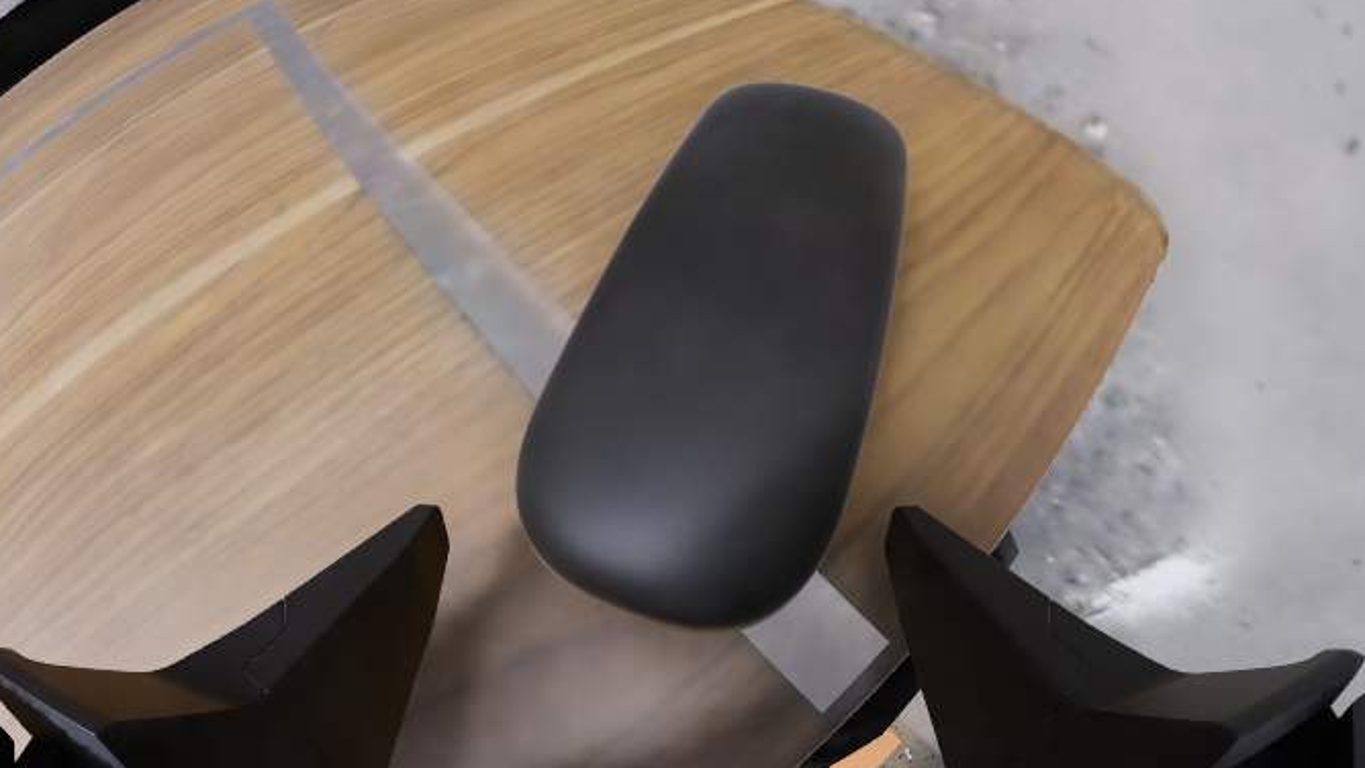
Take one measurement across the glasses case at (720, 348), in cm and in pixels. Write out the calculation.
Physical size ~ 6.0 cm
Endpoints: (588, 296), (872, 409)
Size in the image = sqrt((872 - 588)**2 + (409 - 296)**2) = 306 px
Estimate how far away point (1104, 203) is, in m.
0.199
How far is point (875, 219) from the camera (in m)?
0.136
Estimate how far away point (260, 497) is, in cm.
13.0
